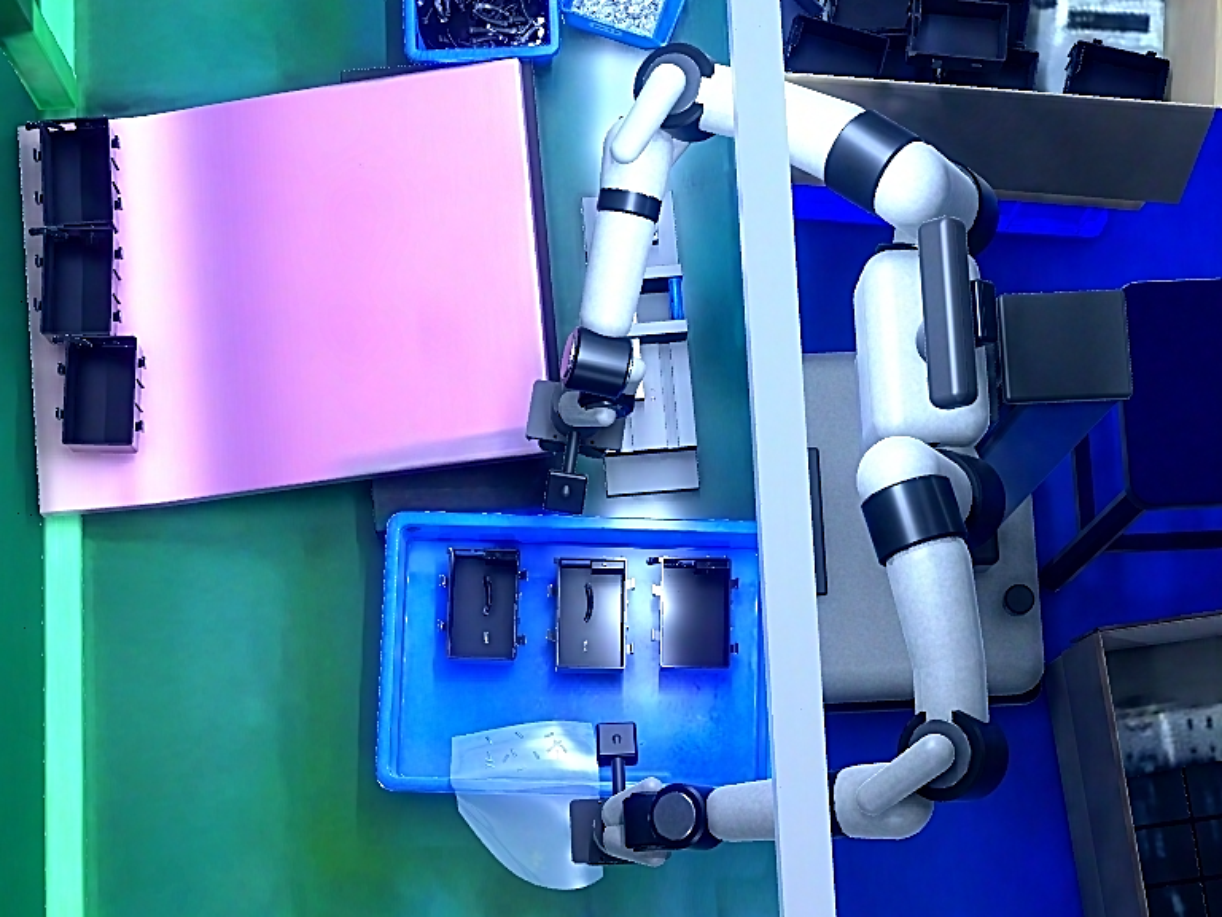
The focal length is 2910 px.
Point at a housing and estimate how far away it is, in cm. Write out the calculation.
Pixel: (93, 147)
Endpoints: (71, 117), (80, 225)
Size in pixels = sqrt((80 - 71)**2 + (225 - 117)**2) = 108 px
Actual size ~ 12.7 cm
Depth = focal length * actual size / size in pixels = 2910 * 12.7 / 108 = 342.2 cm
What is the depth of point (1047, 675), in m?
4.011
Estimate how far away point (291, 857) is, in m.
3.219
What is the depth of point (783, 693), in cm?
228.1
